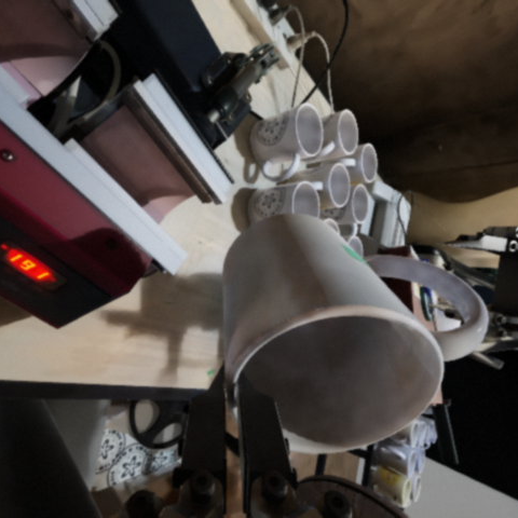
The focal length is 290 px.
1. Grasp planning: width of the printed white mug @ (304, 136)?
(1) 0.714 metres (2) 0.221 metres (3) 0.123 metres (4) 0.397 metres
(3) 0.123 metres
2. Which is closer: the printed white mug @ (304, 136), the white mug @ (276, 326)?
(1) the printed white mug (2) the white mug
(2) the white mug
